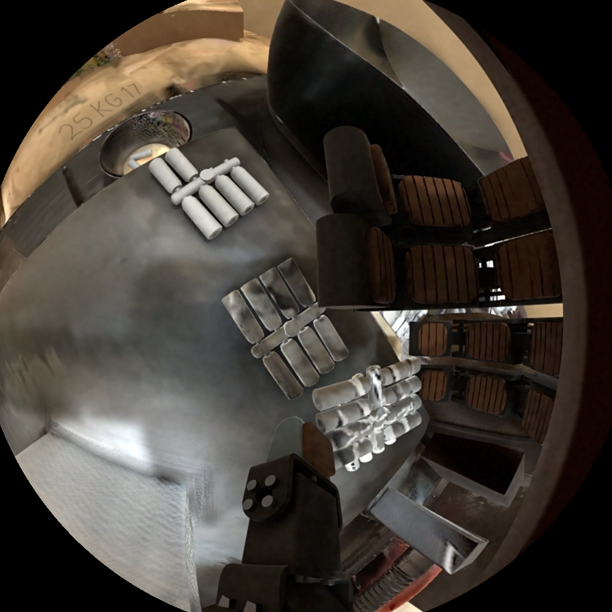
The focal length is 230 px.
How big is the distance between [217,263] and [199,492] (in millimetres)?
130

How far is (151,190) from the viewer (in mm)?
94

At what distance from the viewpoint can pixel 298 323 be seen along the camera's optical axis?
0.373 feet

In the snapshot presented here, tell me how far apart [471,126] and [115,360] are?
0.582 m

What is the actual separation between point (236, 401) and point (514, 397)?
13.8 centimetres

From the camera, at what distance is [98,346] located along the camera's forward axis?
7.8cm

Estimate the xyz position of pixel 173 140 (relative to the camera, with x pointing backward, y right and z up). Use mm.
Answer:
(-178, -151, 189)

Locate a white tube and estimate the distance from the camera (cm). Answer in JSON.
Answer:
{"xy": [202, 223], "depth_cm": 9.8}

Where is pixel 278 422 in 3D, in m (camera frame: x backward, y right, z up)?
(-0.112, -0.015, -0.064)

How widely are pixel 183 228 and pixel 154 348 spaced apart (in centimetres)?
6.2

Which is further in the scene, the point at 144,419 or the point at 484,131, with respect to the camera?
the point at 484,131

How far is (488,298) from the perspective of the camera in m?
0.061

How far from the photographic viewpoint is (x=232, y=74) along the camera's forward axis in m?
0.241

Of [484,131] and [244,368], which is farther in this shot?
[484,131]

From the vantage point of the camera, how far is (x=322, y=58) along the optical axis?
10.9cm

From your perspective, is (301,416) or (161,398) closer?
(161,398)

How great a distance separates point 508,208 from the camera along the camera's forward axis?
0.150 ft

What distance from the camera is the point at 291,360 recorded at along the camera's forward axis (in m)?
0.111
